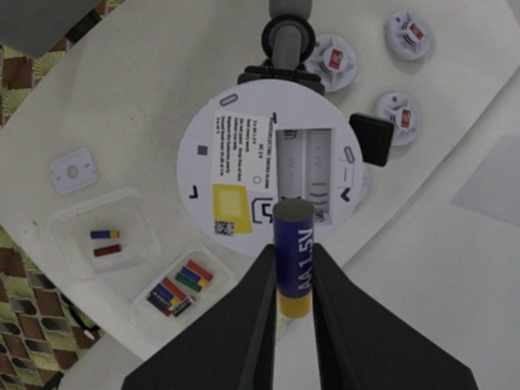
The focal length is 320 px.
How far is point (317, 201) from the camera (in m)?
0.180
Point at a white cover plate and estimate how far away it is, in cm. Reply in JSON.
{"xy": [69, 160], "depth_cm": 40.9}
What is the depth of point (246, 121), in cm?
14.6
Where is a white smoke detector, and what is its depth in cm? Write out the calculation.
Position in the image: (247, 160)
Edge pixels: (177, 184), (359, 147)
Size in the image = √((359 − 177)² + (184 − 147)²) = 186 px
Real size ≈ 9.4 cm
Distance = focal length × real size / size in the image = 320 × 9.4 / 186 = 16.2 cm
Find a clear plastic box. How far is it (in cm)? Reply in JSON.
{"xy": [141, 246], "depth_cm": 46.4}
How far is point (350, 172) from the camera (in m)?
0.158
